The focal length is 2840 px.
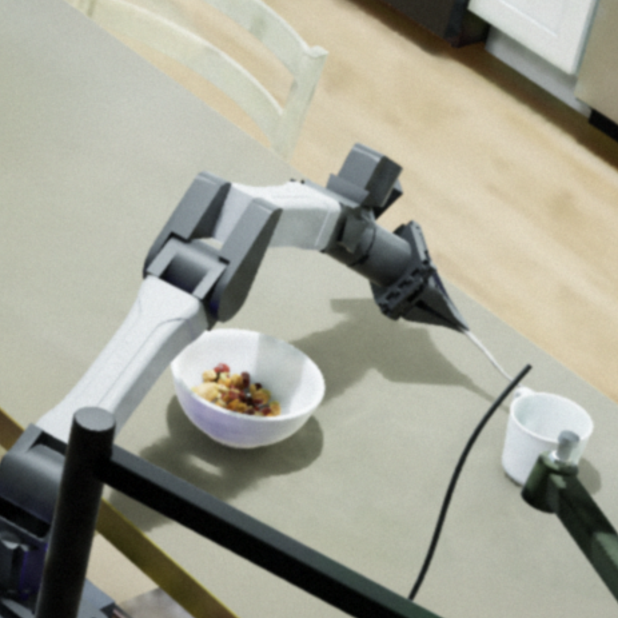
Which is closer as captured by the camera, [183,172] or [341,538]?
[341,538]

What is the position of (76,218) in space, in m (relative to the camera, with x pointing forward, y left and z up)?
(3.311, 0.271, 0.106)

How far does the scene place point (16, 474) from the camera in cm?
265.5

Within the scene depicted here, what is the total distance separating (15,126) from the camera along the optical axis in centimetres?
346.2

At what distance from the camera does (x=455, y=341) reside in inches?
128.01

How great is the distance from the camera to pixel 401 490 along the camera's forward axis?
9.791 feet

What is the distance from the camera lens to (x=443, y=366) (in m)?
3.202

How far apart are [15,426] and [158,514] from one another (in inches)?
7.68

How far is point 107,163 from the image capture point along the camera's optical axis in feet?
11.255

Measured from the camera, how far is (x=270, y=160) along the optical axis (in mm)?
3515

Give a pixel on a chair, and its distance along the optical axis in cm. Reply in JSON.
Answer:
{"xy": [270, 122], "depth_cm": 383.0}

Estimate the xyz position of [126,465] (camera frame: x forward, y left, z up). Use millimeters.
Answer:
(2068, 133, -114)

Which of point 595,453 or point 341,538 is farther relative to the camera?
point 595,453

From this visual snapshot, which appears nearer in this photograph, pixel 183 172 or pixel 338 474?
pixel 338 474

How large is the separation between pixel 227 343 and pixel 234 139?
21.93 inches

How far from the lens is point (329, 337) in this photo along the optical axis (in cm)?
320.5

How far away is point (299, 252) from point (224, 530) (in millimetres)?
1328

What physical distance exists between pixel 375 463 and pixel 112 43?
35.70 inches
